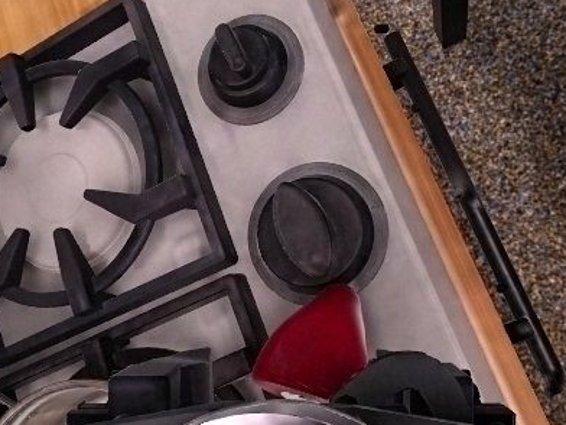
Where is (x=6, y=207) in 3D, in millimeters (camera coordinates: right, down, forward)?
(-132, -2, 260)

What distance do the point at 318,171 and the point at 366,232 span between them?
34mm

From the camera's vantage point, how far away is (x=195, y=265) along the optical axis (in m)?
0.219

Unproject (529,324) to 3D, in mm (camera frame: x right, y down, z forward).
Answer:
(115, 52, 241)

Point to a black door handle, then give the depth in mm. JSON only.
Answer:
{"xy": [490, 243], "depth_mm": 257}

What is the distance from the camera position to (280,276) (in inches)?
8.17

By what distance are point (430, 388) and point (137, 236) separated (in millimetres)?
153

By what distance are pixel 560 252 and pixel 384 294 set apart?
0.568 meters

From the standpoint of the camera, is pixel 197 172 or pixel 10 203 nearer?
pixel 197 172

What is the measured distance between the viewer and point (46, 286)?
255 millimetres

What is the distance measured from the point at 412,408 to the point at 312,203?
98 mm

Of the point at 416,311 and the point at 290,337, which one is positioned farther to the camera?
the point at 416,311

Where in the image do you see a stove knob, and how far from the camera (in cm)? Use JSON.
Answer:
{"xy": [263, 57], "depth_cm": 22.0}

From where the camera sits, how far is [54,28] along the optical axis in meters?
0.291

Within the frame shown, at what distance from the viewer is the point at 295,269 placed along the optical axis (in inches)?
8.12

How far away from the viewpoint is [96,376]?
0.217m

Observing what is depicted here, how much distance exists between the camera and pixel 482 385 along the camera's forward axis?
0.191 m

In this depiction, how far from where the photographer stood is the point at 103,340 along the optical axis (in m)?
0.221

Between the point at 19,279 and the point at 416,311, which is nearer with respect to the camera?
the point at 416,311
